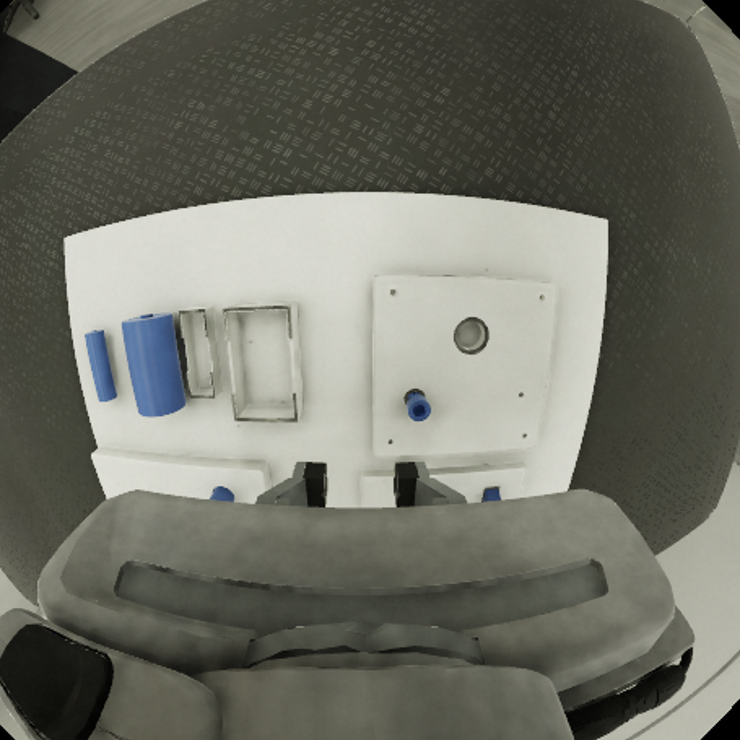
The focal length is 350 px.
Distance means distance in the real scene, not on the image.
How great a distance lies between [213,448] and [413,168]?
0.726 ft

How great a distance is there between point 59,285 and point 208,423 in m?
0.17

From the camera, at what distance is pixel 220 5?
130 mm

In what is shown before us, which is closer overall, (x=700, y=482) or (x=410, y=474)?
(x=410, y=474)

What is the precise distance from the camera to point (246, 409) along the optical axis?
20.4cm

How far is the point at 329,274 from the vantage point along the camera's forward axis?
7.45 inches

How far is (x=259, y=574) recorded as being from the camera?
81 millimetres

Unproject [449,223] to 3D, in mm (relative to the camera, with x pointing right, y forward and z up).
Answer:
(46, 183, 83)

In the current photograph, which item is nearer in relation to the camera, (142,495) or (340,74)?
(142,495)

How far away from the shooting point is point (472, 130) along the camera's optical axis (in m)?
0.17

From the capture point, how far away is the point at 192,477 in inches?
8.27

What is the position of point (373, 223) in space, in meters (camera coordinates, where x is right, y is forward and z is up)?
(0.002, 0.182, 0.081)

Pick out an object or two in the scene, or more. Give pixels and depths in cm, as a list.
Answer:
- thin blue rod [96,350]: 18.2 cm
- large blue cylinder [145,368]: 16.8 cm

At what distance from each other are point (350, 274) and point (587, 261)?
15.5 cm

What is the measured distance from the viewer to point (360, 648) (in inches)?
2.02

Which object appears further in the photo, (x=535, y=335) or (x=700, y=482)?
(x=700, y=482)

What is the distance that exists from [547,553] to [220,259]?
0.21 meters

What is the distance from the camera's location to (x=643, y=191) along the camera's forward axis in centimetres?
18.0
